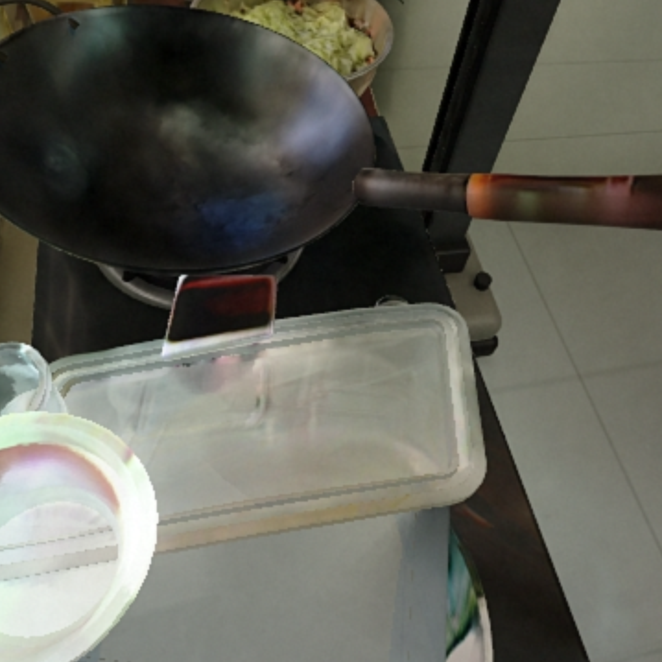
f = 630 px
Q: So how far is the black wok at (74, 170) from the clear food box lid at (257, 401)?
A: roughly 352 millimetres
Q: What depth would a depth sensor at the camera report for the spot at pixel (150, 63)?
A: roughly 634 millimetres
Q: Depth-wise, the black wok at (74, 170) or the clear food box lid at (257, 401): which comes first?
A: the clear food box lid
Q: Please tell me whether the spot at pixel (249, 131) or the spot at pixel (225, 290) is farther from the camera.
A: the spot at pixel (249, 131)
